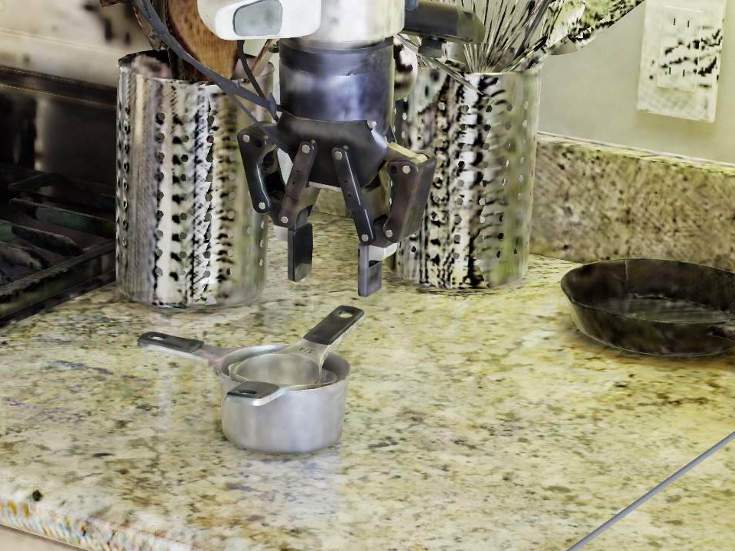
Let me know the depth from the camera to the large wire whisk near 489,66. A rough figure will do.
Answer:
1.7 m
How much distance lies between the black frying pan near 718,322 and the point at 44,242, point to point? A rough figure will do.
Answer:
0.5 m
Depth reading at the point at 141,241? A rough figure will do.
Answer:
1.6 m
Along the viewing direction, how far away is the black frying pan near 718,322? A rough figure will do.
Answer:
1.5 m
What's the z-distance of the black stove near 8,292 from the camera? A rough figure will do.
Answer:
1.6 m
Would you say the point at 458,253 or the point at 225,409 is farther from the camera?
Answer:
the point at 458,253
